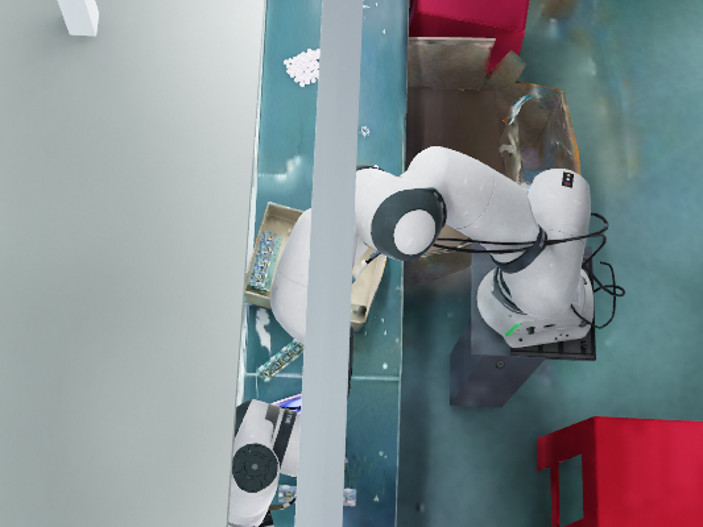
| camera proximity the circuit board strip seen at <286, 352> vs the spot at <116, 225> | The spot at <116, 225>. |
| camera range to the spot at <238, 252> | 1.61 metres. |
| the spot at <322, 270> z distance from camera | 1.29 metres. |
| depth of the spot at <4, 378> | 1.53 metres. |
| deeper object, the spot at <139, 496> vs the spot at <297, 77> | The spot at <297, 77>. |
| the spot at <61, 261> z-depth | 1.59 metres. |
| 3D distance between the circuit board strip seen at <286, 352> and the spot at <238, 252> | 0.60 metres. |
